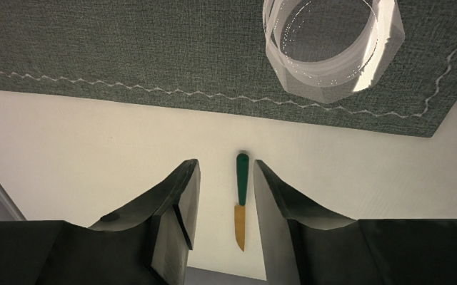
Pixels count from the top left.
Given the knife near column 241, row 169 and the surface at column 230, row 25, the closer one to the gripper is the surface at column 230, row 25.
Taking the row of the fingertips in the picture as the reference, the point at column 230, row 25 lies above it.
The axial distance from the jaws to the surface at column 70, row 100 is 0.144 m.
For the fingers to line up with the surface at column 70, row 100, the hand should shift 0.179 m left.
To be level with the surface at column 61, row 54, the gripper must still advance 0.154 m.
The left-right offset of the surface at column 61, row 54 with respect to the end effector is 0.166 m left.
